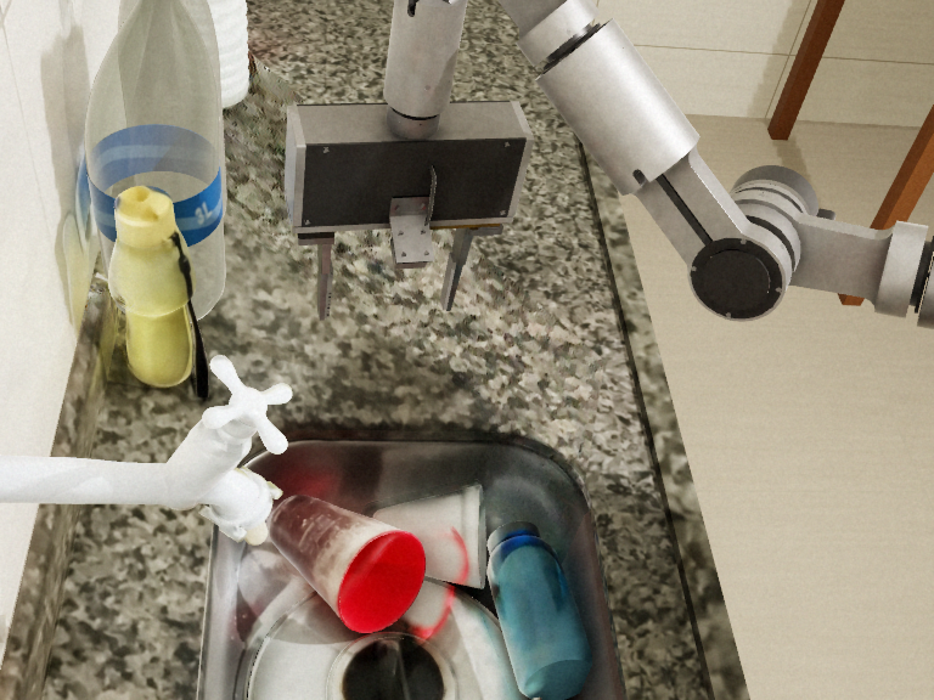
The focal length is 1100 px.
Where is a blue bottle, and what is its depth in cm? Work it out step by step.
Position in the image: (529, 600)
Endpoints: (501, 629), (577, 607)
Span in the image = sqrt((577 - 501)^2 + (629 - 607)^2) = 79 px
True span ≈ 6.6 cm
Distance = focal length * true span / span in the image = 1100 * 6.6 / 79 = 91.9 cm
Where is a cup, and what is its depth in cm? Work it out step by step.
Position in the image: (371, 586)
Endpoints: (271, 539), (417, 595)
Span in the image = sqrt((417 - 271)^2 + (595 - 539)^2) = 156 px
True span ≈ 13.8 cm
Distance = focal length * true span / span in the image = 1100 * 13.8 / 156 = 97.3 cm
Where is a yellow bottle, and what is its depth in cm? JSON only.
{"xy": [162, 286], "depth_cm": 83.4}
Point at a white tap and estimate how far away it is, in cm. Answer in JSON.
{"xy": [208, 468], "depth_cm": 54.8}
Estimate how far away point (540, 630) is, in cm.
87.4
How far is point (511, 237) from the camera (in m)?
1.118
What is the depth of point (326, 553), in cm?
87.6
